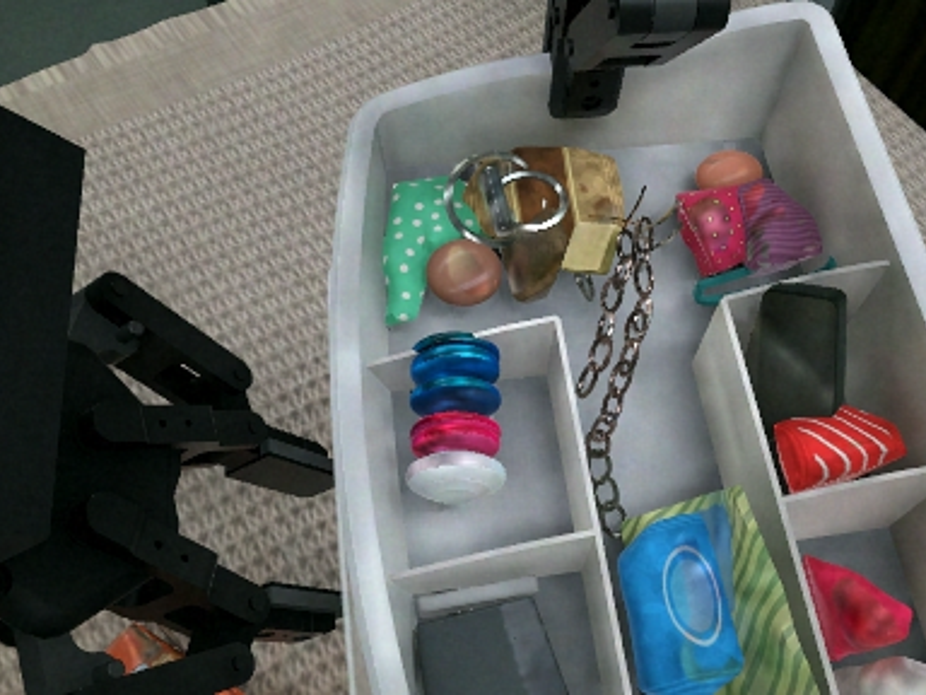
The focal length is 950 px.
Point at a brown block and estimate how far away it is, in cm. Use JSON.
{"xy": [531, 235], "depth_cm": 28.9}
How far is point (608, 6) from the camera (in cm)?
20.0
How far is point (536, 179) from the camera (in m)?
0.296
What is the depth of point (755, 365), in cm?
26.0
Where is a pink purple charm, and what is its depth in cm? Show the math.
Position in the image: (729, 184)
Edges: (704, 159), (762, 275)
Apparent size = √((762 − 704)² + (275 − 159)²) = 130 px
Real size ≈ 4.3 cm
Depth = focal length × real size ÷ apparent size = 950 × 4.3 ÷ 130 = 31.4 cm
